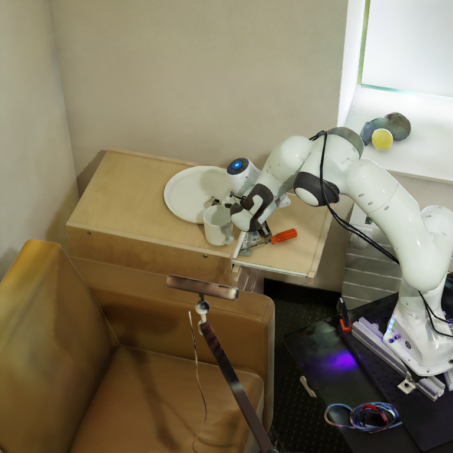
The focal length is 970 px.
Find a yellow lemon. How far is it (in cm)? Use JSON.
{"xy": [381, 140], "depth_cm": 320.9}
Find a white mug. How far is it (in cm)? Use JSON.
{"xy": [222, 229], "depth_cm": 293.5}
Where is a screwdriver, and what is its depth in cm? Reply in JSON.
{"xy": [292, 234], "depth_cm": 305.2}
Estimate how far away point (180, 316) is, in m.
2.931
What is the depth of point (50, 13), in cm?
313.2
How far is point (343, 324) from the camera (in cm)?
274.3
